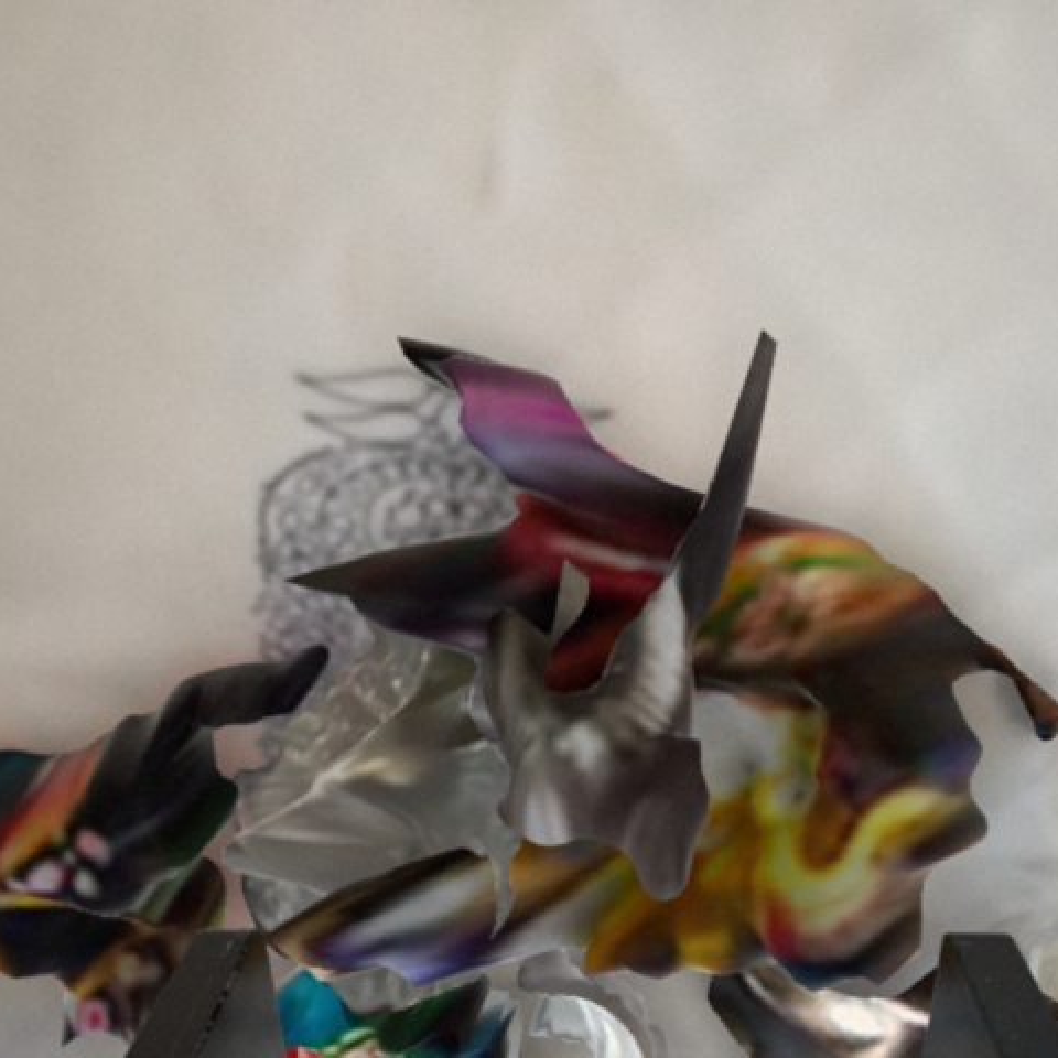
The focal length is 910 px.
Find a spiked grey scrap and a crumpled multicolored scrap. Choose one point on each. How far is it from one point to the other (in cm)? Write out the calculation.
Spiked grey scrap: at (631, 728), depth ≈ 14.1 cm
Crumpled multicolored scrap: at (80, 873), depth ≈ 18.2 cm
Difference in the image plane ≈ 11.5 cm
Depth difference = 18.2 - 14.1 = 4.1 cm
Straight-line distance = √(difference in the image plane² + depth difference²) = √(11.5² + 4.1²) = 12.2 cm
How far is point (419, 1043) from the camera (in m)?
0.21
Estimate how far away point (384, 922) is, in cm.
16.7
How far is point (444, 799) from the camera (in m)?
0.18
